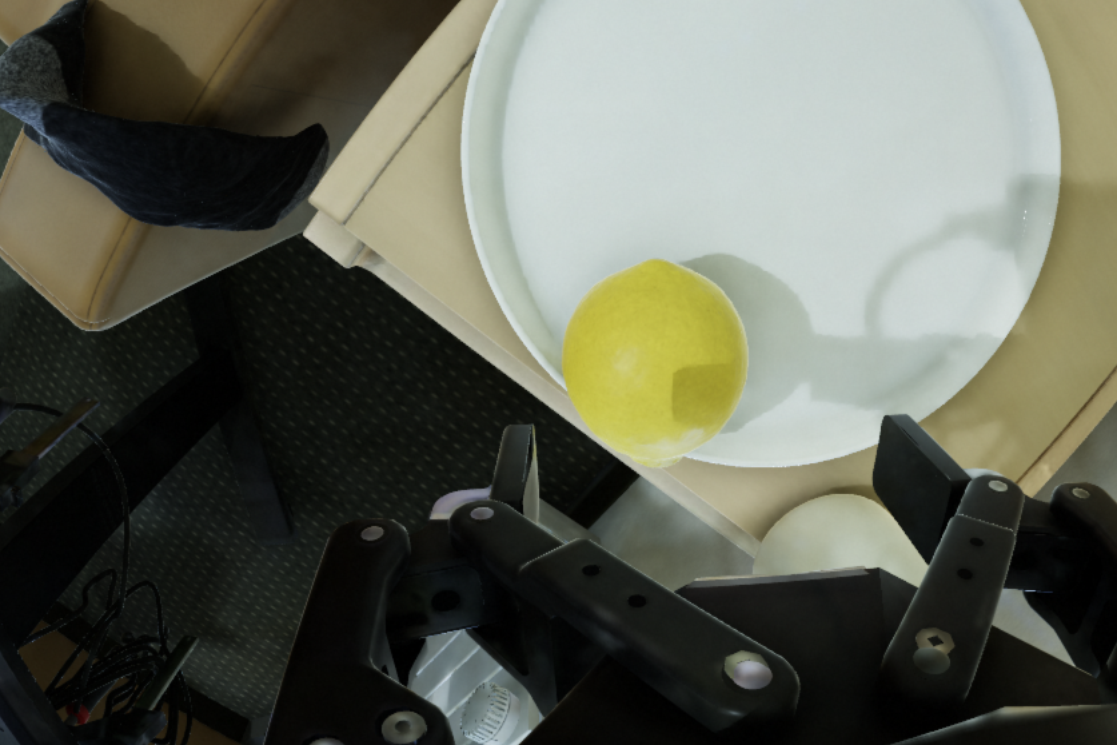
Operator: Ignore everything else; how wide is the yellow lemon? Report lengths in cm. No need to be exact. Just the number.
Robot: 7
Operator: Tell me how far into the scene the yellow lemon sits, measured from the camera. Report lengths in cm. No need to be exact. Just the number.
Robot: 21
